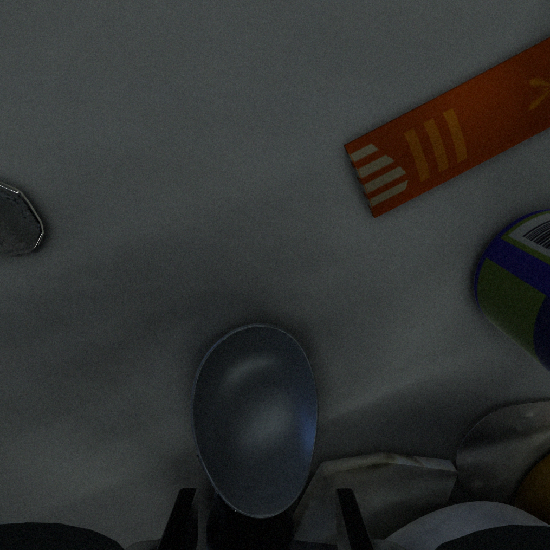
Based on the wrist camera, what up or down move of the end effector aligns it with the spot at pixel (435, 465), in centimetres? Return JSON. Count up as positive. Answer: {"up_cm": 0.4}
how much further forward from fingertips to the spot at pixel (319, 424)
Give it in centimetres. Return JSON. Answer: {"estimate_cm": 0.7}
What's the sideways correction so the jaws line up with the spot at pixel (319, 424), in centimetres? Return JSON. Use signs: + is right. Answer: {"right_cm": 2.2}
